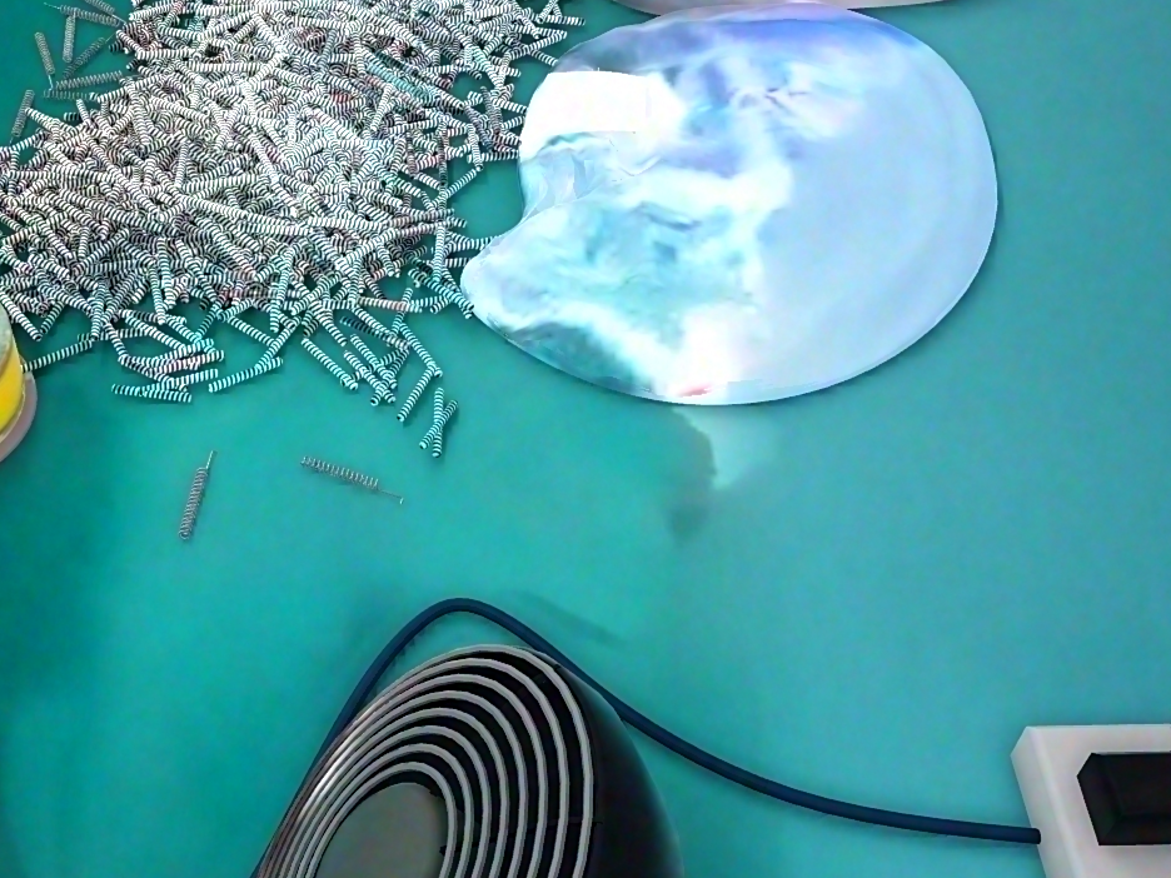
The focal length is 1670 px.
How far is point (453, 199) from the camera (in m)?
0.939
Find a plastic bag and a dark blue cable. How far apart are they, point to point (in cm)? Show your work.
Plastic bag: pixel (643, 216), depth ~ 88.5 cm
Dark blue cable: pixel (526, 635), depth ~ 74.1 cm
Difference in the image plane ~ 21.4 cm
Depth difference = 88.5 - 74.1 = 14.4 cm
Distance = sqrt(difference in the image plane**2 + depth difference**2) = sqrt(21.4**2 + 14.4**2) = 25.8 cm
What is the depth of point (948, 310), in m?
0.873
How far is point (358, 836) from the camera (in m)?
0.573
